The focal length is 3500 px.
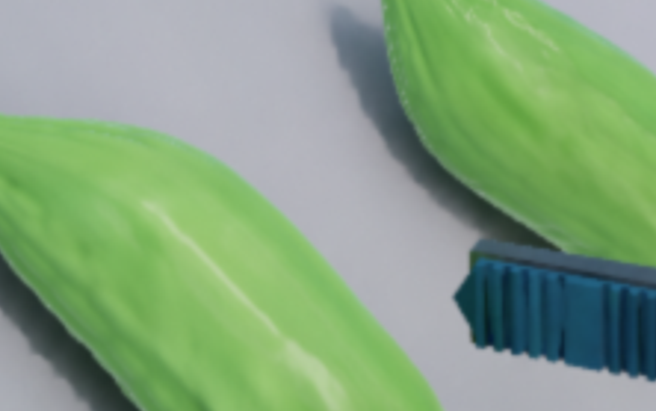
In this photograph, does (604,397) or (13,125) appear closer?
(13,125)

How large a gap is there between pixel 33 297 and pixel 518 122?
13.9 centimetres

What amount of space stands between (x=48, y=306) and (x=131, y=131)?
0.129 ft

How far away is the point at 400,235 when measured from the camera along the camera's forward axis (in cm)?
81.9

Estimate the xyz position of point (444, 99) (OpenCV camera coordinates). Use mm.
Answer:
(27, -25, 813)

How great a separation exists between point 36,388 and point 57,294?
21 mm

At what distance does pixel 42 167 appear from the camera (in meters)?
0.70

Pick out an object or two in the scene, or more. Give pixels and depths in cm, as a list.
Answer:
- green bitter melon (178, 326): 69.8 cm

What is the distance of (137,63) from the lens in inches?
31.13

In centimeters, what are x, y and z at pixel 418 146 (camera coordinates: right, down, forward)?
(2.2, -1.4, 84.2)

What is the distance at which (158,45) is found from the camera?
0.80 m

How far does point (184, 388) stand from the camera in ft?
2.30

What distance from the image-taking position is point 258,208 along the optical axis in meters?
0.71

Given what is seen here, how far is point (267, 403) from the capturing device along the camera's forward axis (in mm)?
697

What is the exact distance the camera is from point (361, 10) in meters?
0.86

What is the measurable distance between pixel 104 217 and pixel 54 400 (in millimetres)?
43
